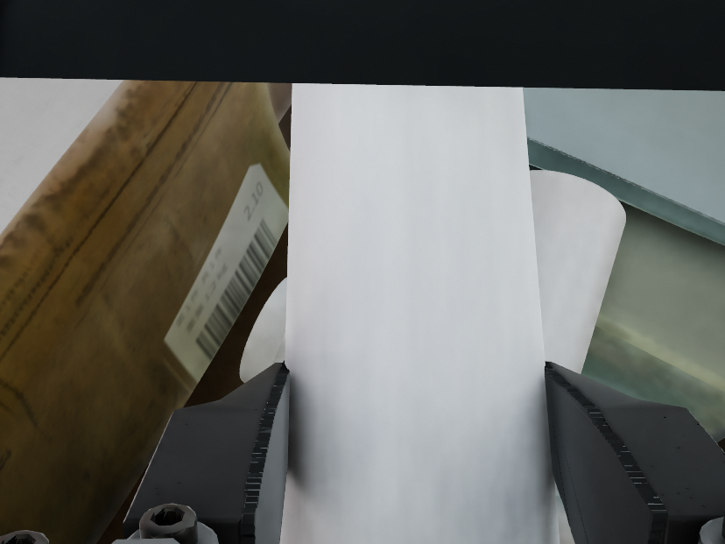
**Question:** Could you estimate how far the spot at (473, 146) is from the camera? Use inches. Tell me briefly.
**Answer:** Along the camera's viewing axis, the spot at (473, 146) is 5.3 in out.

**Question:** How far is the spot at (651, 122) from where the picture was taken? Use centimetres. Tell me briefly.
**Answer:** The spot at (651, 122) lies at roughly 30.5 cm from the camera.

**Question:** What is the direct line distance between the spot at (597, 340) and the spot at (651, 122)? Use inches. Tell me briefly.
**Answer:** The straight-line distance between the spot at (597, 340) and the spot at (651, 122) is 3.2 in.

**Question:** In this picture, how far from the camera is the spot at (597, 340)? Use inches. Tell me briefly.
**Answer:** Looking through the camera, the spot at (597, 340) is about 12.2 in away.

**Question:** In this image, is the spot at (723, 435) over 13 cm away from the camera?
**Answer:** yep

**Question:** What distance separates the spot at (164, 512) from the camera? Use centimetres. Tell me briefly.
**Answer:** The spot at (164, 512) appears at a camera distance of 8.0 cm.

